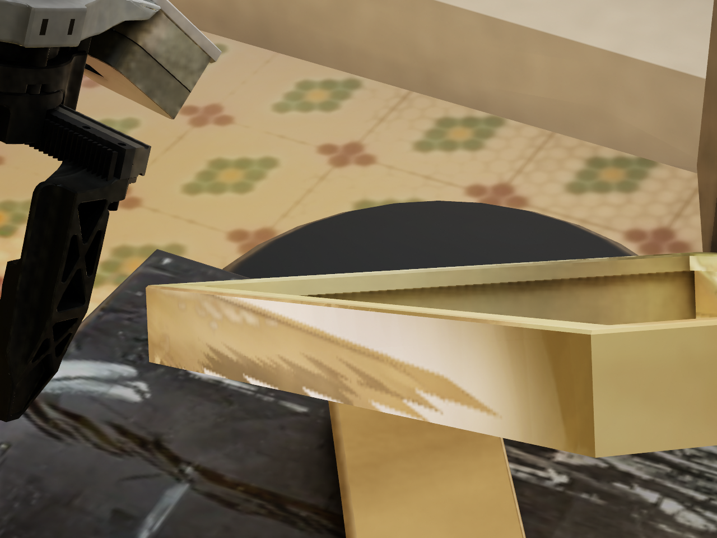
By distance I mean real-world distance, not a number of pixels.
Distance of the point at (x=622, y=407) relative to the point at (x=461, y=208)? 963 millimeters
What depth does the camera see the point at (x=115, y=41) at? 626 millimeters
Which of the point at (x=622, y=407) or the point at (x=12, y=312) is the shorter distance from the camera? the point at (x=622, y=407)
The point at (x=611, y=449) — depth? 429 millimeters
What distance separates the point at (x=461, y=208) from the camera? 1390 millimeters
